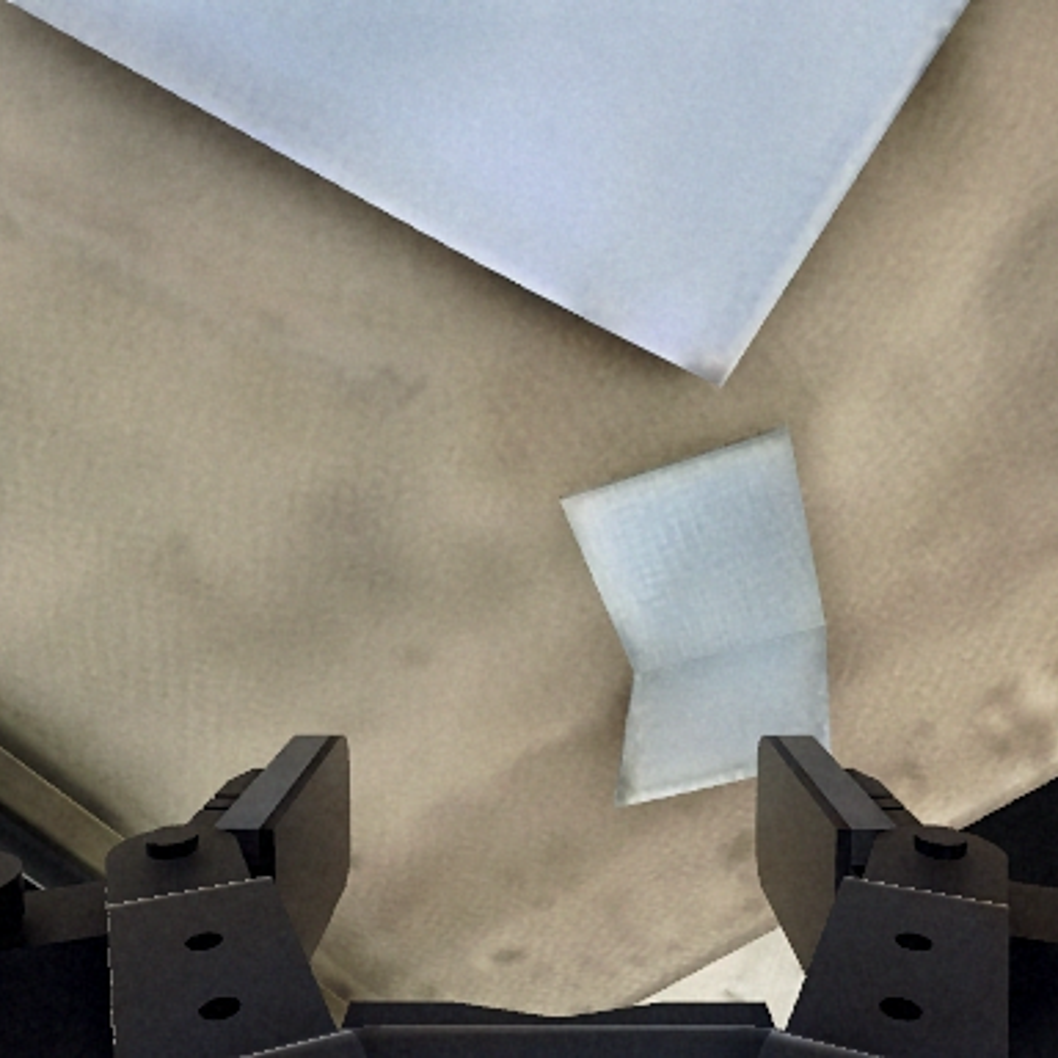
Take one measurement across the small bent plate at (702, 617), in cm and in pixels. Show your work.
Real size ≈ 5.7 cm
Edges: (674, 460), (732, 781)
Size in pixels = √((732 - 674)² + (781 - 460)²) = 326 px
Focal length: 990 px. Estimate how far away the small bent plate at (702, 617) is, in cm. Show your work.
Distance = focal length · real size / size in pixels = 990 · 5.7 / 326 = 17.3 cm
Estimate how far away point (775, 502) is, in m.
0.170
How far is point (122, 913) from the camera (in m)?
0.073
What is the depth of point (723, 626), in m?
0.180
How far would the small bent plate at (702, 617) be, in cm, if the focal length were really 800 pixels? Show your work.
Distance = focal length · real size / size in pixels = 800 · 5.7 / 326 = 14.0 cm
